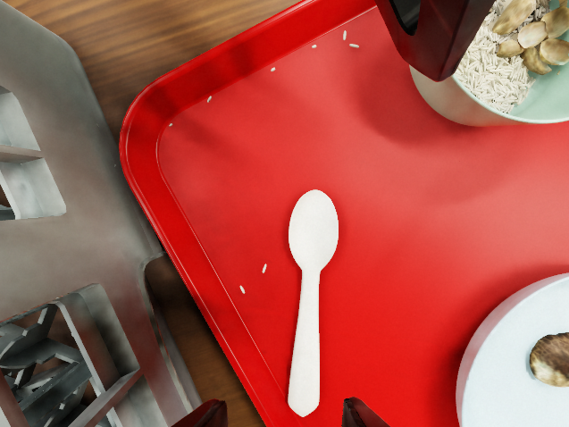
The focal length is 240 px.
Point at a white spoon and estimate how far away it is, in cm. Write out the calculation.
Position in the image: (322, 240)
Endpoints: (312, 411), (313, 190)
Size in the image = sqrt((313 - 312)**2 + (411 - 190)**2) = 221 px
Actual size ~ 15.7 cm
Depth = focal length * actual size / size in the image = 240 * 15.7 / 221 = 17.0 cm
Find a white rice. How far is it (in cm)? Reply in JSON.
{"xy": [505, 33], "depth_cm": 15.0}
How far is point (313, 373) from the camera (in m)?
0.171
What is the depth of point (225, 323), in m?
0.164
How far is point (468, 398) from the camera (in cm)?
18.0
